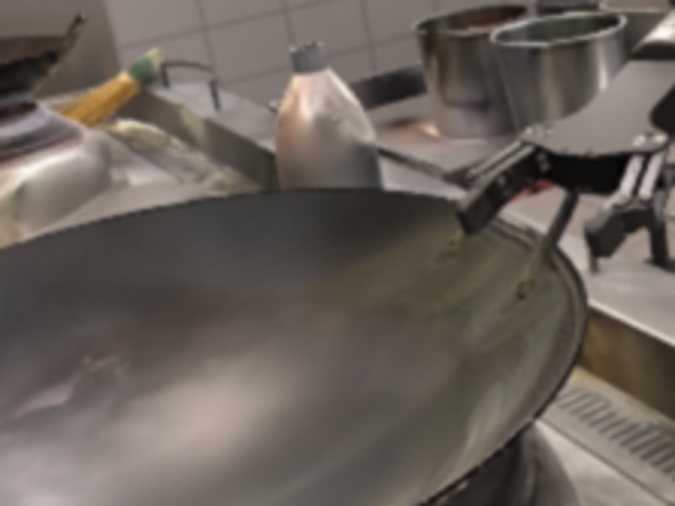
[INFO] the plastic sauce bottle at [307, 122] observed depth: 91.3 centimetres
[INFO] the surface at [152, 95] or the black wok at [122, 468] farther away: the surface at [152, 95]
[INFO] distance camera to the surface at [146, 474]: 69.9 centimetres
